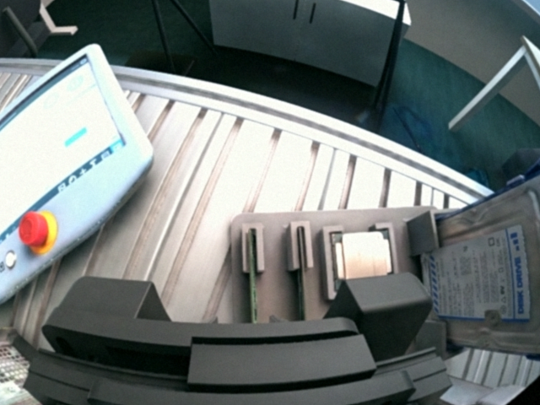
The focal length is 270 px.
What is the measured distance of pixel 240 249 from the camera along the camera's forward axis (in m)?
0.214

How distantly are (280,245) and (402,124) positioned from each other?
1.389m

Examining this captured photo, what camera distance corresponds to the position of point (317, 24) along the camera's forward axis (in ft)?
3.468

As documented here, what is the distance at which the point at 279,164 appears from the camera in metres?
0.249

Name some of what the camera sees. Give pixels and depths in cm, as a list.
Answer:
- control tablet (93, 160): 19.5 cm
- green ram module (251, 256): 18.4 cm

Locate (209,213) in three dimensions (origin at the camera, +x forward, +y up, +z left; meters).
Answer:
(0.229, -0.009, 0.052)

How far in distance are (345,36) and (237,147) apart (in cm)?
117.9

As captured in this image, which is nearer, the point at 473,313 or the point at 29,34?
the point at 473,313

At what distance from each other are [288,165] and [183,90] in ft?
0.513

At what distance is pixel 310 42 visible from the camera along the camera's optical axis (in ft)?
3.855

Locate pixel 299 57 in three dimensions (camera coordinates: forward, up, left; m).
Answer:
(1.293, 0.774, -0.165)

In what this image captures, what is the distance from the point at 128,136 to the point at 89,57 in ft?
0.479

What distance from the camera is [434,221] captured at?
0.636ft

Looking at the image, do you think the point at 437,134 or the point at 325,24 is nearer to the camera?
the point at 325,24

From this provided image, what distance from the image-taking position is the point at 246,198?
0.236 m

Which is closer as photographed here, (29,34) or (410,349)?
(410,349)

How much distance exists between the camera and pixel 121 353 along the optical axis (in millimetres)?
40

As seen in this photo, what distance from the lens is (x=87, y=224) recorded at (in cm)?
17.7
